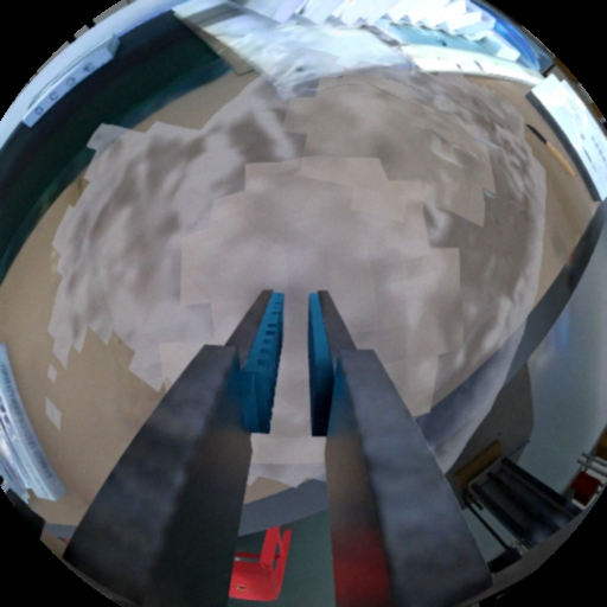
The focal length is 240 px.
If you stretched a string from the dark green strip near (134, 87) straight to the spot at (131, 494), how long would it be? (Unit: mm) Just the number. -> 374
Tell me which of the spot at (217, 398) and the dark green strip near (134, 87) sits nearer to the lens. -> spot at (217, 398)
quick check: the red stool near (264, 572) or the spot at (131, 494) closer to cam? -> spot at (131, 494)
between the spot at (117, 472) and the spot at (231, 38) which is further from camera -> spot at (231, 38)
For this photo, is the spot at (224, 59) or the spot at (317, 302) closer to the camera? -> spot at (317, 302)
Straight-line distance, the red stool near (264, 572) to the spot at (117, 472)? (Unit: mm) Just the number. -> 970
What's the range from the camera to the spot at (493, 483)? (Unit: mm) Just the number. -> 403
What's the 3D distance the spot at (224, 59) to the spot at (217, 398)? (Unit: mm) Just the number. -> 310
